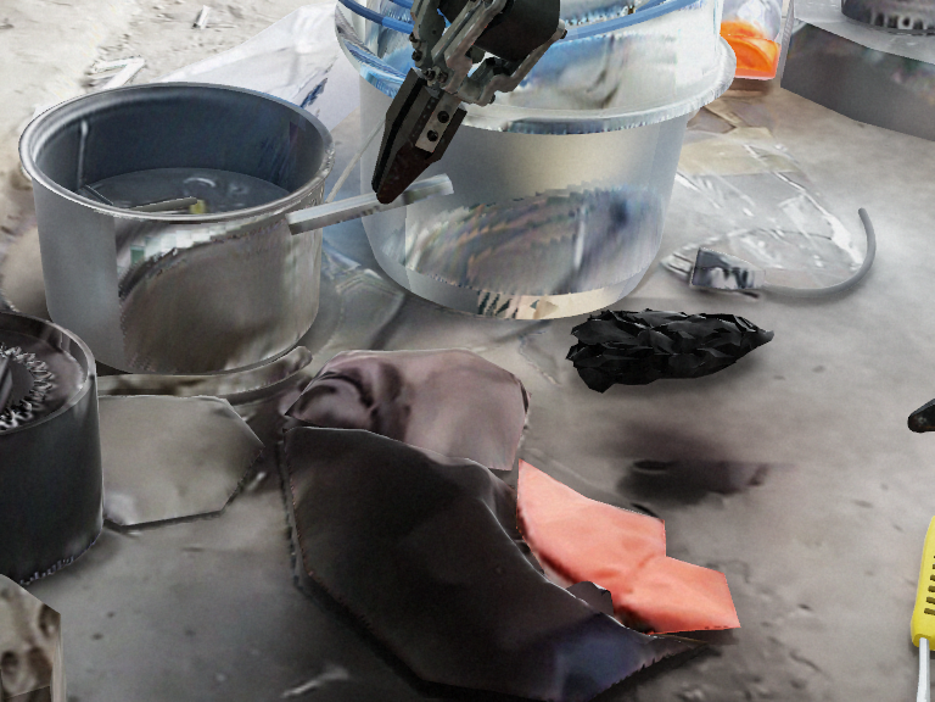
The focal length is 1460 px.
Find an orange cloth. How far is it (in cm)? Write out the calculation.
Location: (645, 590)
Opposite edges: (516, 519), (736, 612)
Apparent span = √((736 - 516)² + (612 - 519)²) = 239 px
Physical span ≈ 11.3 cm
Distance from the camera = focal length · physical span / apparent span = 1460 · 11.3 / 239 = 69.0 cm
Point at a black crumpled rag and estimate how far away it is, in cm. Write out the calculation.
Location: (638, 335)
Opposite edges: (566, 357), (758, 327)
Apparent span = √((758 - 566)² + (357 - 327)²) = 194 px
Physical span ≈ 11.7 cm
Distance from the camera = focal length · physical span / apparent span = 1460 · 11.7 / 194 = 88.1 cm
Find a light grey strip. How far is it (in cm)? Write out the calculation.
Location: (336, 211)
Opposite edges: (288, 224), (451, 183)
Apparent span = √((451 - 288)² + (224 - 183)²) = 168 px
Physical span ≈ 7.9 cm
Distance from the camera = focal length · physical span / apparent span = 1460 · 7.9 / 168 = 68.7 cm
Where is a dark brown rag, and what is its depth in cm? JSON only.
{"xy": [421, 545], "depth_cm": 65.7}
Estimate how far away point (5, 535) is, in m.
0.641
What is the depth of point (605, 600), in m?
0.640
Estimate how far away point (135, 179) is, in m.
0.889
